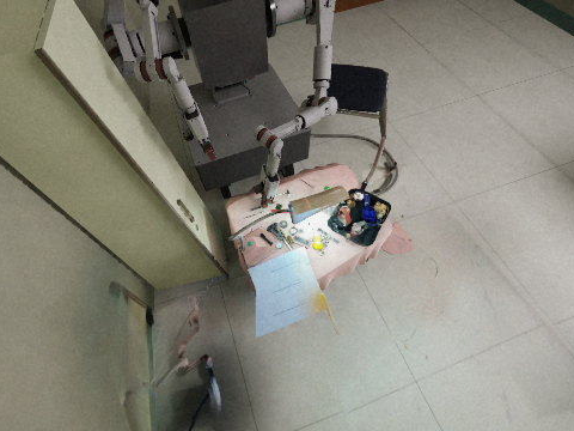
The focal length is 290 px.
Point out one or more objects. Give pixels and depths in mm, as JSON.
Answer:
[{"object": "desk lamp", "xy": [307, 205], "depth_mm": 914}, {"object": "black case", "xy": [365, 236], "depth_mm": 1112}, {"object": "cabinet", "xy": [102, 89], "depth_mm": 624}]

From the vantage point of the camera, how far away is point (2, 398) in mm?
499

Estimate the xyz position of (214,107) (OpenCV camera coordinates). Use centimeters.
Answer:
(-36.9, -54.5, 140.9)

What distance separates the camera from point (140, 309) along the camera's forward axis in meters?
1.15

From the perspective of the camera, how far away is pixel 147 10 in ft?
2.11

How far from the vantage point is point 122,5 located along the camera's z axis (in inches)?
32.90

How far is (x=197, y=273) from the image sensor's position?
1.30m

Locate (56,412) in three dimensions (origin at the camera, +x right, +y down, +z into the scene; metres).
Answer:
(-0.534, 0.456, 0.616)

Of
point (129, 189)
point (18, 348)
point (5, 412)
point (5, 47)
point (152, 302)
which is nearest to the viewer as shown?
point (5, 47)

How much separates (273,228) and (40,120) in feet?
2.52

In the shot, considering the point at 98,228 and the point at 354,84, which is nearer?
the point at 98,228

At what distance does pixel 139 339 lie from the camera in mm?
1086

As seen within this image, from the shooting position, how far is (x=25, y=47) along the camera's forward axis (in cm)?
45.9

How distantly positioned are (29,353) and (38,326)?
0.202ft

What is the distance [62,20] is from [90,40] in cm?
9.7

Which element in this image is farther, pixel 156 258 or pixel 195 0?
pixel 156 258

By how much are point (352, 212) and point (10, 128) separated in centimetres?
104.7

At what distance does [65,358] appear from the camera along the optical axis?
676 millimetres
